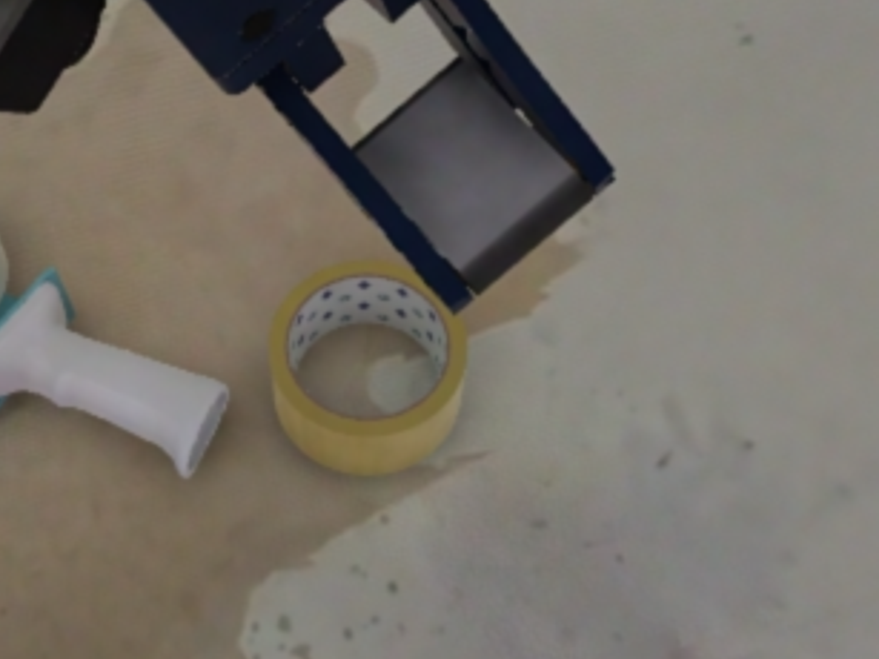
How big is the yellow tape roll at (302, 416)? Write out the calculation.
Actual span ≈ 10.4 cm
Opposite edges: (367, 261), (367, 474)
Apparent span = 474 − 261 = 213 px
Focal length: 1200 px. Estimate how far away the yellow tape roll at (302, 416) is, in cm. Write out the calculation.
Distance from the camera = focal length × actual span / apparent span = 1200 × 10.4 / 213 = 58.6 cm
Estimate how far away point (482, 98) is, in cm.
17.9
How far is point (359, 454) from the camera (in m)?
0.565
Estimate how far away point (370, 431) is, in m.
0.549
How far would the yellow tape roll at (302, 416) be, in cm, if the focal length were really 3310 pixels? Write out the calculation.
Distance from the camera = focal length × actual span / apparent span = 3310 × 10.4 / 213 = 161.6 cm
